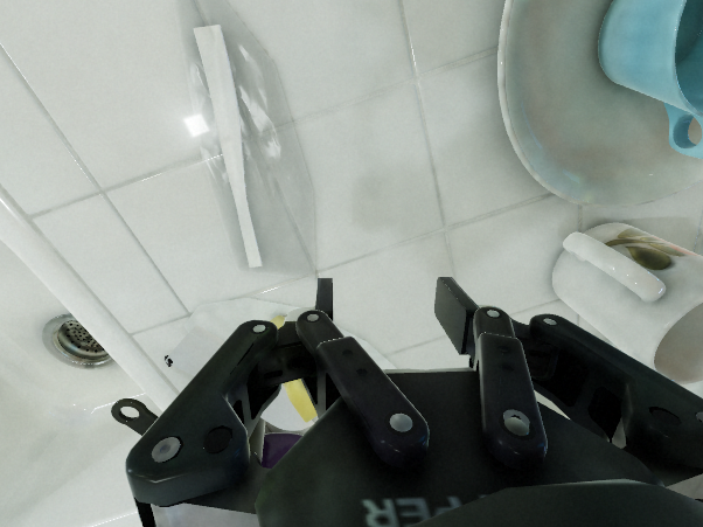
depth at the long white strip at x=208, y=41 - 18.4 centimetres
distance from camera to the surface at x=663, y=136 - 23.8 centimetres
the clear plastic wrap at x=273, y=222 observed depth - 24.3 centimetres
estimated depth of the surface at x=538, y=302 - 31.1 centimetres
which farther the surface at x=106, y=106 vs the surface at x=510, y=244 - the surface at x=510, y=244
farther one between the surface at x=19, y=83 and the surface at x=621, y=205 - the surface at x=621, y=205
